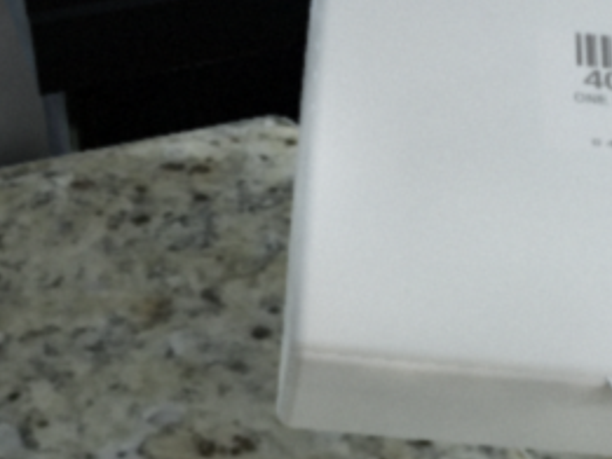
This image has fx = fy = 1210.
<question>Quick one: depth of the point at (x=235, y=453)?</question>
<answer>The depth is 13.9 inches.</answer>
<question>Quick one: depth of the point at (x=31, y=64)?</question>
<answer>The depth is 55.6 inches.</answer>
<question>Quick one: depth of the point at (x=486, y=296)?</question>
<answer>The depth is 8.5 inches.</answer>
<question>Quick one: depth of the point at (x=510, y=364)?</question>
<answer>The depth is 8.3 inches.</answer>
